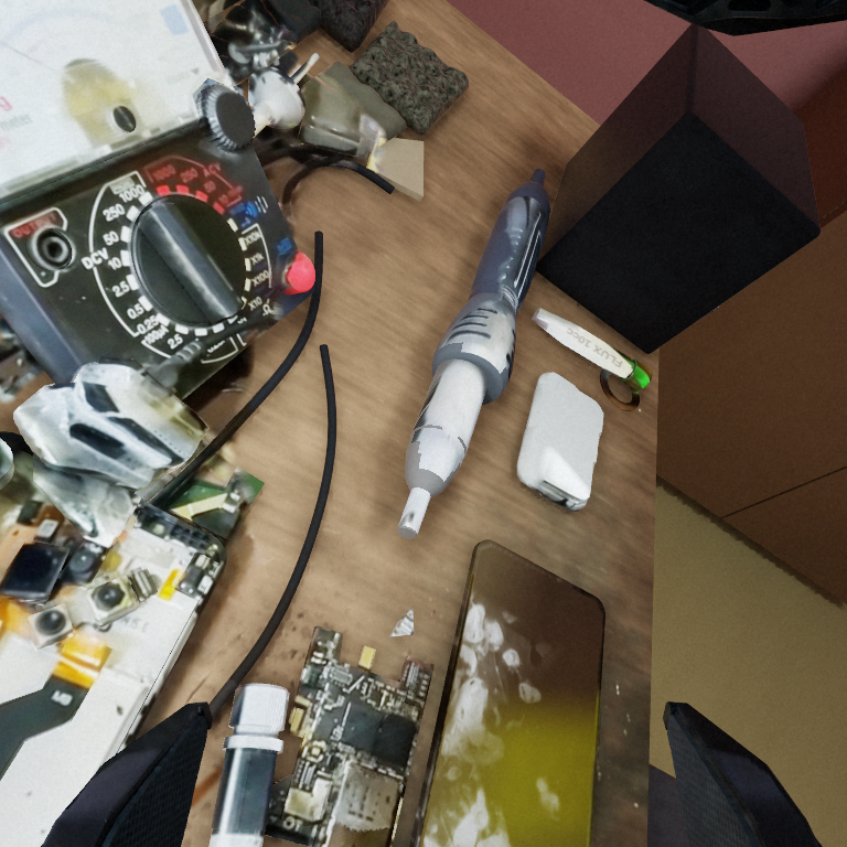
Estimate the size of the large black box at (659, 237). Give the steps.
Real size ≈ 16.6 cm
Edges: (592, 313), (781, 100)
Size in pixels = sqrt((781 - 592)^2 + (313 - 100)^2) = 285 px
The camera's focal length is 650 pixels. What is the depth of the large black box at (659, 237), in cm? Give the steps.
Distance = focal length * real size / size in pixels = 650 * 16.6 / 285 = 37.9 cm
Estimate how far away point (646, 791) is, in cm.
26.8
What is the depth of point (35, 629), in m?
0.173
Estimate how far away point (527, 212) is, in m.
0.361
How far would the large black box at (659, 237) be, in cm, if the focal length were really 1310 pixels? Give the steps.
Distance = focal length * real size / size in pixels = 1310 * 16.6 / 285 = 76.3 cm
